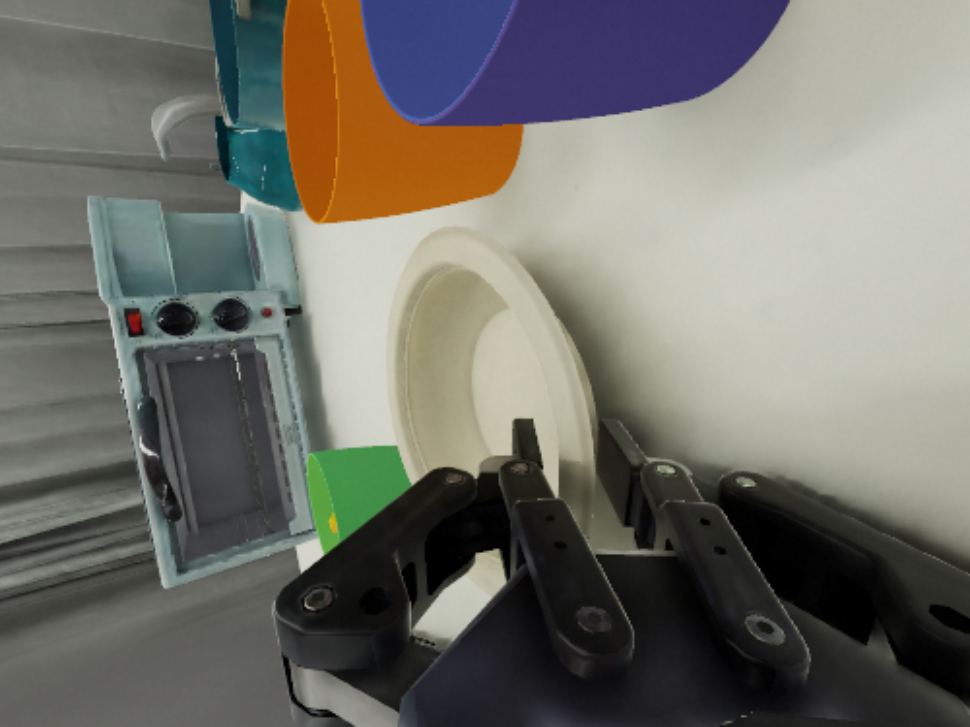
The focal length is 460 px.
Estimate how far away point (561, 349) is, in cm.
13.3
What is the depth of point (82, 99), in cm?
84.8
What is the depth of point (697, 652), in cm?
7.2
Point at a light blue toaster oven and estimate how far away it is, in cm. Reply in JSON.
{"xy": [239, 462], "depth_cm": 53.7}
